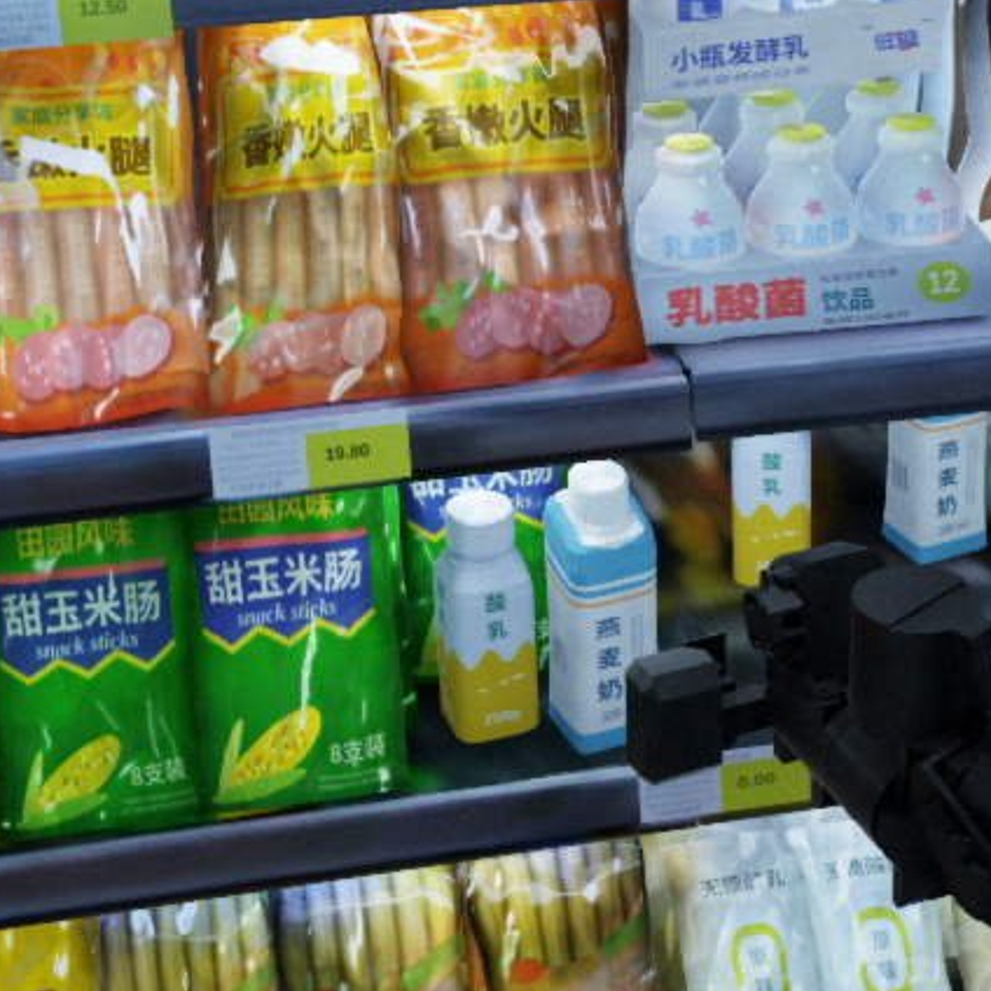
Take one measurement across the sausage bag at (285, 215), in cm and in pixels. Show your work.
Physical span ~ 9.3 cm
Edges: (205, 220), (399, 209)
Apparent span = sqrt((399 - 205)**2 + (220 - 209)**2) = 194 px
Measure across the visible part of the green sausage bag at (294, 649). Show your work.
Physical span ~ 10.5 cm
Edges: (192, 659), (396, 641)
Apparent span = sqrt((396 - 192)**2 + (659 - 641)**2) = 205 px
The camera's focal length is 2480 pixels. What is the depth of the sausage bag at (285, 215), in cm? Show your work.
Distance from the camera = focal length * physical span / apparent span = 2480 * 9.3 / 194 = 118.9 cm
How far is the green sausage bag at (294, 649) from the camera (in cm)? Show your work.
Distance from the camera = focal length * physical span / apparent span = 2480 * 10.5 / 205 = 127.0 cm
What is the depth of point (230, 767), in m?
1.269
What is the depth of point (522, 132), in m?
1.220
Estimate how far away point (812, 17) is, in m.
1.311
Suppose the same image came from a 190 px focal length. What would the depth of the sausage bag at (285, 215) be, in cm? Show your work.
Distance from the camera = focal length * physical span / apparent span = 190 * 9.3 / 194 = 9.1 cm
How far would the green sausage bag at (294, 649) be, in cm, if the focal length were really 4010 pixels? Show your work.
Distance from the camera = focal length * physical span / apparent span = 4010 * 10.5 / 205 = 205.4 cm
